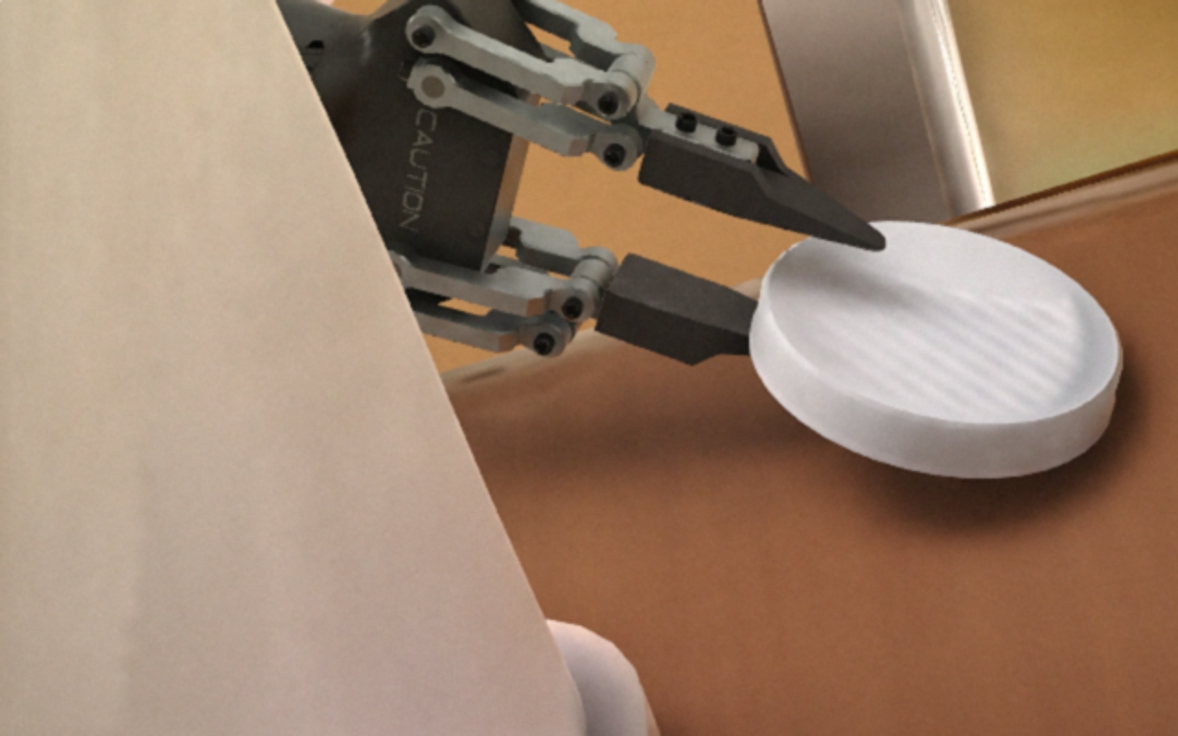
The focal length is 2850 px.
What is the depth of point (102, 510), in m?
0.322
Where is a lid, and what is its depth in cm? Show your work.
Location: (972, 317)
Edge pixels: (758, 305), (1115, 394)
Size in pixels = √((1115 − 758)² + (394 − 305)²) = 368 px
True size ≈ 8.6 cm
Distance from the camera = focal length × true size / size in pixels = 2850 × 8.6 / 368 = 66.6 cm
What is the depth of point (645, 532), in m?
0.697
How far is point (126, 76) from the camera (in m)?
0.394
